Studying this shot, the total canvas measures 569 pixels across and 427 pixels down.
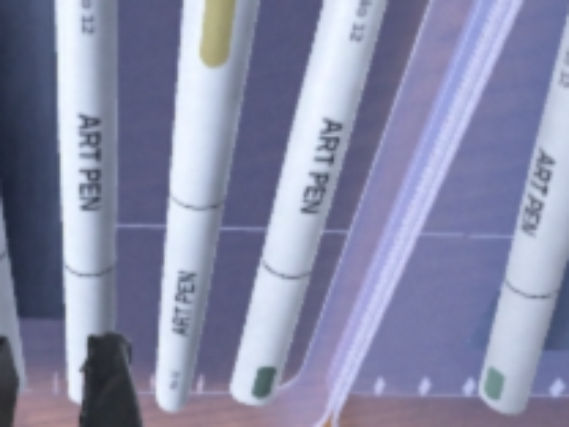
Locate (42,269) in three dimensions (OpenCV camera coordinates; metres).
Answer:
(-0.060, 0.014, 0.143)

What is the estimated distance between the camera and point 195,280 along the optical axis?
0.138 meters

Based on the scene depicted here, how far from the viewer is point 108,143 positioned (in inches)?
4.45

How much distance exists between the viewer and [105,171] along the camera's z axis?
4.57 inches

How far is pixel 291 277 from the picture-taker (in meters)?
0.143

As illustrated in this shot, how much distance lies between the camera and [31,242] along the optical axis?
5.39 inches

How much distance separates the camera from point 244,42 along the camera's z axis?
4.14 inches

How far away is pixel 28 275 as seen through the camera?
0.143 m

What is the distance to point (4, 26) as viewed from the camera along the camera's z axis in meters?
0.105

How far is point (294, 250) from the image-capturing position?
5.41 inches

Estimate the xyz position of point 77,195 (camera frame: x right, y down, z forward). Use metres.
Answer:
(-0.041, -0.004, 0.117)
